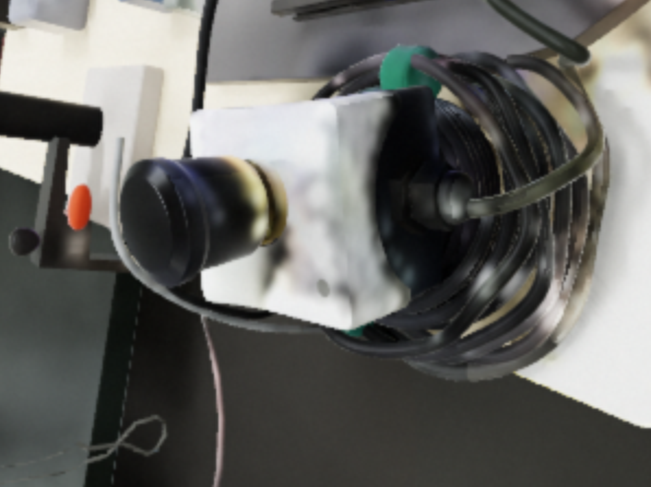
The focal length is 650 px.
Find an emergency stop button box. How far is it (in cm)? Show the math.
Location: (335, 258)
Opposite edges: (286, 102), (310, 320)
Size in the image = √((310 - 286)² + (320 - 102)²) = 219 px
Actual size ≈ 7.3 cm
Distance from the camera = focal length · actual size / size in the image = 650 · 7.3 / 219 = 21.7 cm
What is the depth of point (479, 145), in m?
0.26
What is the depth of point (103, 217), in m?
0.51
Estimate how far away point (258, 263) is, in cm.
23.0
